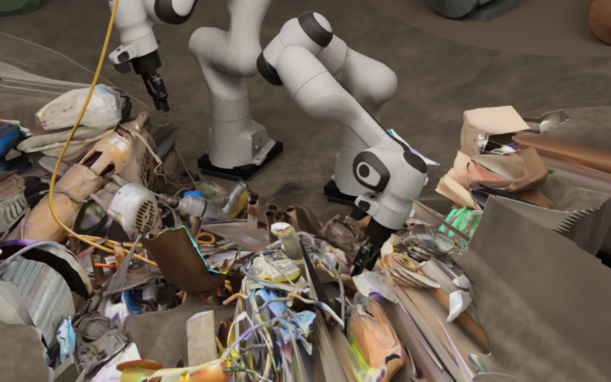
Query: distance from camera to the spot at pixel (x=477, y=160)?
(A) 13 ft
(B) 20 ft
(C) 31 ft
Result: A
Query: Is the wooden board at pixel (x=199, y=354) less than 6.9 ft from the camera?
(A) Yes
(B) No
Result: B
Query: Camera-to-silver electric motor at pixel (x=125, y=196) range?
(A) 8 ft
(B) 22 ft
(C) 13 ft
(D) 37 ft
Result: C
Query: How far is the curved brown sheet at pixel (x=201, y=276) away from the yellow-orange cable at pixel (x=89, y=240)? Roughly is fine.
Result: 1 ft
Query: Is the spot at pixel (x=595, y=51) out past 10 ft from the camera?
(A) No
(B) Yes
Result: B
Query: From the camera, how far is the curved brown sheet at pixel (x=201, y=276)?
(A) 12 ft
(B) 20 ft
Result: A
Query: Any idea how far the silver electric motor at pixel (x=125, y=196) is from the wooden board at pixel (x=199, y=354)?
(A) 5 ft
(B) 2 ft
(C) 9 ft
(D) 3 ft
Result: B
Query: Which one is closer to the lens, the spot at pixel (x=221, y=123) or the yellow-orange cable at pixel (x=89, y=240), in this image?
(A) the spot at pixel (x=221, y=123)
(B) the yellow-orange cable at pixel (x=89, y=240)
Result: B
